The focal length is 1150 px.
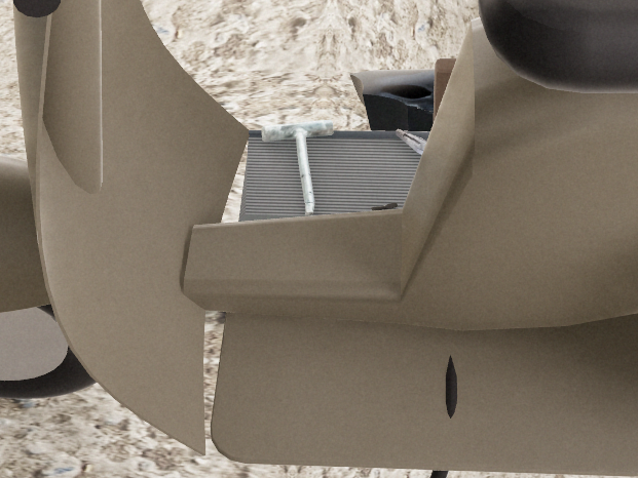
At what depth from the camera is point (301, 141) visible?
1735 millimetres

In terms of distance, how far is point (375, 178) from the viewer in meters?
1.711

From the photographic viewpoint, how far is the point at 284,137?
175.4cm

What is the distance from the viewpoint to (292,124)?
1.752 metres

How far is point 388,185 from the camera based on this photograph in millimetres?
1702

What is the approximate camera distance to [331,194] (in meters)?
1.695
